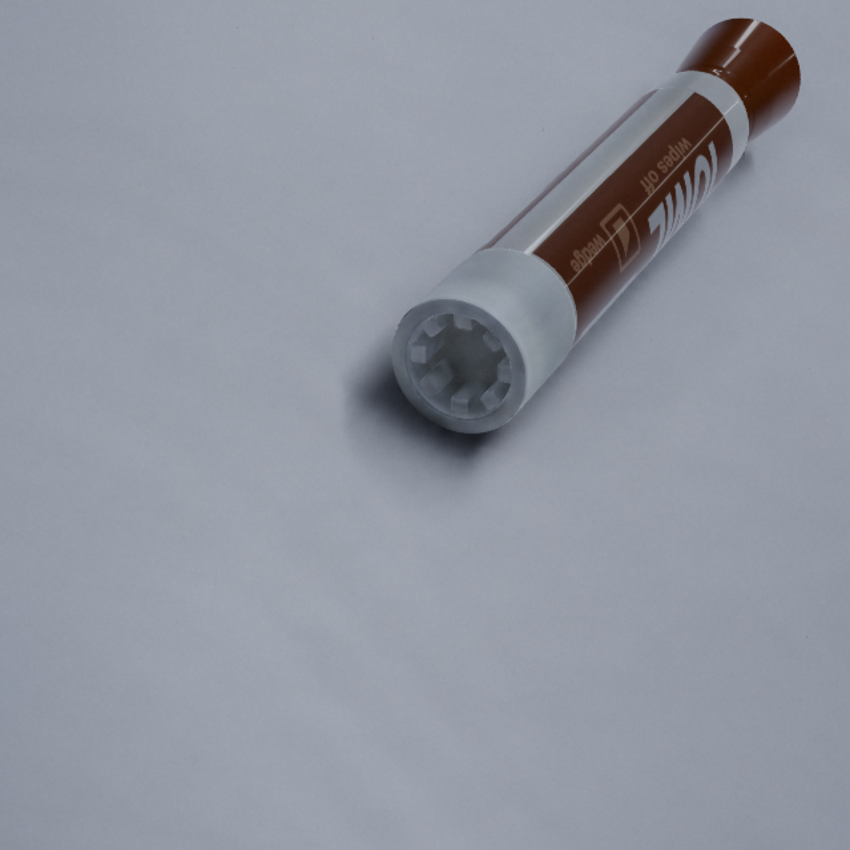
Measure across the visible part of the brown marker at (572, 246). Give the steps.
Actual size ≈ 1.7 cm
Edge pixels: (528, 202), (619, 293)
Size in the image = √((619 - 528)² + (293 - 202)²) = 129 px
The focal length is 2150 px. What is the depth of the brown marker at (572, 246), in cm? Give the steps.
Depth = focal length · actual size / size in the image = 2150 · 1.7 / 129 = 28.3 cm
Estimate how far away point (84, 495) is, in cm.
23.6
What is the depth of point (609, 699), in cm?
24.4
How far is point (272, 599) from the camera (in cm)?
23.5
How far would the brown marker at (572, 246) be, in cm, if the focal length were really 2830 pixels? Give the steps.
Depth = focal length · actual size / size in the image = 2830 · 1.7 / 129 = 37.3 cm
